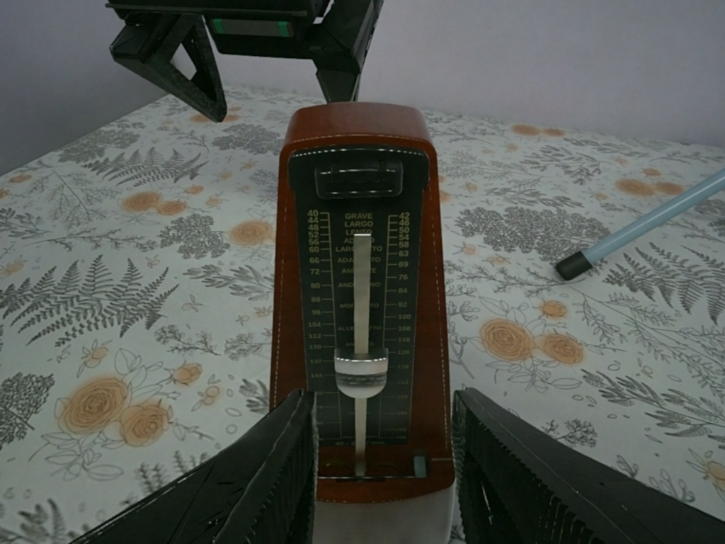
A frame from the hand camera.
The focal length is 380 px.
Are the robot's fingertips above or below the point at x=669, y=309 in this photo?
below
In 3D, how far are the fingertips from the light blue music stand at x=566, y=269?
~0.292 metres
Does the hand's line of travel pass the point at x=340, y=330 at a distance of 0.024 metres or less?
yes
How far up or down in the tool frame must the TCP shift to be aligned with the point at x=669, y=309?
down: 0.069 metres
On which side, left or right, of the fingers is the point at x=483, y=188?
right
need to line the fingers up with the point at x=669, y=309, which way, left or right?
right
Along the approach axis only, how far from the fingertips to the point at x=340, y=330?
~0.038 metres
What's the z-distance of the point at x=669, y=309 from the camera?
~0.313 metres
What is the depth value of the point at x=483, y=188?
~0.449 metres
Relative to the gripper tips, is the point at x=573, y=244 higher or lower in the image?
higher
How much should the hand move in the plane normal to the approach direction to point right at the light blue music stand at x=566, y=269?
right: 0.168 metres, down: 0.042 metres
